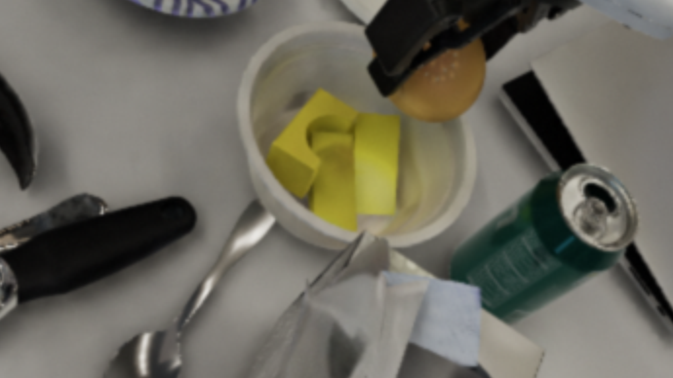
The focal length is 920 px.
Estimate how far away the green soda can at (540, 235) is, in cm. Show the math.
Real size ≈ 6.3 cm
Endpoints: (513, 201), (580, 286)
Size in the image = √((580 - 513)² + (286 - 201)²) = 108 px
Distance from the camera = focal length · real size / size in the image = 920 · 6.3 / 108 = 53.7 cm
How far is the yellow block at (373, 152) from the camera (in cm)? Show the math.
Real size ≈ 6.4 cm
Endpoints: (370, 214), (375, 113)
Size in the image = √((375 - 370)² + (214 - 113)²) = 101 px
Distance from the camera = focal length · real size / size in the image = 920 · 6.4 / 101 = 58.3 cm
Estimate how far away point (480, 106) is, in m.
0.677
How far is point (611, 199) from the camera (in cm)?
54.4
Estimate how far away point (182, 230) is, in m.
0.525
